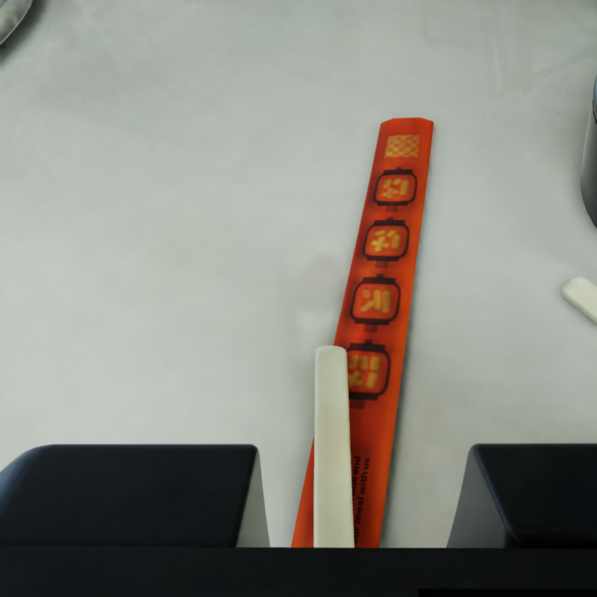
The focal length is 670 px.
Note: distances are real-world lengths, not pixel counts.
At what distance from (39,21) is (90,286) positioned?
0.767 ft

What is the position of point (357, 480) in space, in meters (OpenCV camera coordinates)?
(0.016, 0.050, 0.182)

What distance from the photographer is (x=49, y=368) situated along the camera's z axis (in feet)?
0.77

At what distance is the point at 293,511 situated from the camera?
0.610ft

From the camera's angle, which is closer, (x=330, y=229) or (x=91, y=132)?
(x=330, y=229)

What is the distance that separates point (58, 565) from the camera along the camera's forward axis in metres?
0.04

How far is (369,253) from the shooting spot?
0.23 metres

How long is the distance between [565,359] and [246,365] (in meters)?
0.10

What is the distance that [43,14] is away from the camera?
1.341 ft

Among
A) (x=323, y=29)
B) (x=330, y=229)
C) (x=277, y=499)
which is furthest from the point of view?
(x=323, y=29)

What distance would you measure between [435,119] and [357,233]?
0.235 feet

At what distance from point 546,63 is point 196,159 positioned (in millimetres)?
160

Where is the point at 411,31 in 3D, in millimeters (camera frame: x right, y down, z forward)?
(55, -131, 328)

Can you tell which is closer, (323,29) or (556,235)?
(556,235)

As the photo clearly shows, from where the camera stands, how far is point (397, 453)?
0.19m

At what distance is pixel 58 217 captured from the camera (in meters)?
0.28

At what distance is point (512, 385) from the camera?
0.653ft
